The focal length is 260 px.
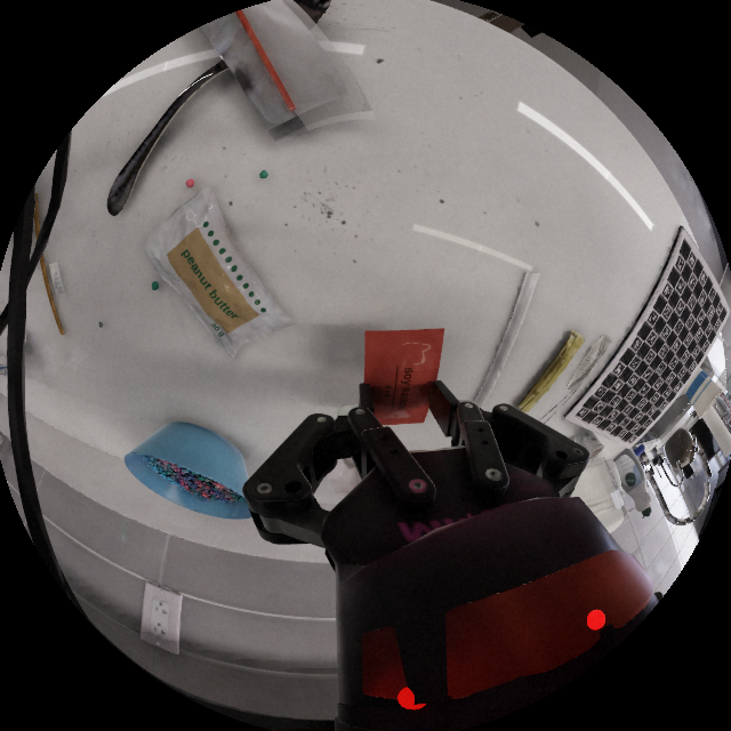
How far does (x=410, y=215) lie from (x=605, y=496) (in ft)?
2.264

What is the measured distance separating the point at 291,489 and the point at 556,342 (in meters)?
0.246

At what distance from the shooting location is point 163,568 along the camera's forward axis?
0.768ft

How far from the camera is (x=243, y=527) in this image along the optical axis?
331mm

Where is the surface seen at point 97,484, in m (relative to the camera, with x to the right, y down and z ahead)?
(-0.513, 0.228, 0.266)

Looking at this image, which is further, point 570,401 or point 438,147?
point 570,401

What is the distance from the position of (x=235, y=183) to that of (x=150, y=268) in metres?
0.093

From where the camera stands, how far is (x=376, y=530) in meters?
0.062

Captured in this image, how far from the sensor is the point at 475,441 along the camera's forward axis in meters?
0.090

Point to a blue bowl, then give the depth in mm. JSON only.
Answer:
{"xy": [178, 448], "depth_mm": 198}

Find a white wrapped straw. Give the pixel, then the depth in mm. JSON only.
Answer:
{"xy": [521, 311], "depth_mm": 171}

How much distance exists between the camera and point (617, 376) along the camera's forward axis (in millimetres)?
218

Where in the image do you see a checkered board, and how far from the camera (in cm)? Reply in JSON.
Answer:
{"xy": [636, 402], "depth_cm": 22.2}

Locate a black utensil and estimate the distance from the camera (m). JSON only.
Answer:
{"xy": [127, 192], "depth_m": 0.091}

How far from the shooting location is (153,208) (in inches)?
4.26

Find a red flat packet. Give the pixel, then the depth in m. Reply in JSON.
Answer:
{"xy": [403, 363], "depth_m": 0.153}

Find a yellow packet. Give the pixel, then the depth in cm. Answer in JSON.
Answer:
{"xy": [543, 382], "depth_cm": 22.0}

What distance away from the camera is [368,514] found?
0.222 feet

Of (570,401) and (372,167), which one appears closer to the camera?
(372,167)

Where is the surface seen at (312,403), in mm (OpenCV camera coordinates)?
(-48, 35, 231)

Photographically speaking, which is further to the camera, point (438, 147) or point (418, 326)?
point (418, 326)

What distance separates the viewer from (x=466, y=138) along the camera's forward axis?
0.100 m

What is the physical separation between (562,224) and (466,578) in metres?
0.209
